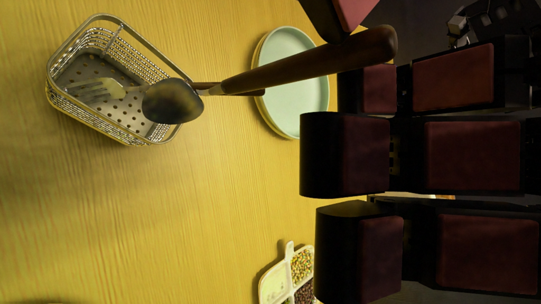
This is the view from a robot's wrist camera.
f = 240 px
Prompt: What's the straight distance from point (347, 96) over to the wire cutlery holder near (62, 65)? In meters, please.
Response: Roughly 0.242 m.

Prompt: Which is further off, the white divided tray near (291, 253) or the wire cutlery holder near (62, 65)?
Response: The white divided tray.

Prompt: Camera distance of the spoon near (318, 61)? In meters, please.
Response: Roughly 0.112 m.

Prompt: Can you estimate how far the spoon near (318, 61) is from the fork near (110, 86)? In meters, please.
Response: Roughly 0.226 m.

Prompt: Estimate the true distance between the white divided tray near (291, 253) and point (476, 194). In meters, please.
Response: Roughly 0.413 m.

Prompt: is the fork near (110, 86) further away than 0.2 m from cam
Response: Yes.

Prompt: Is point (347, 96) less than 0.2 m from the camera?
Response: Yes.

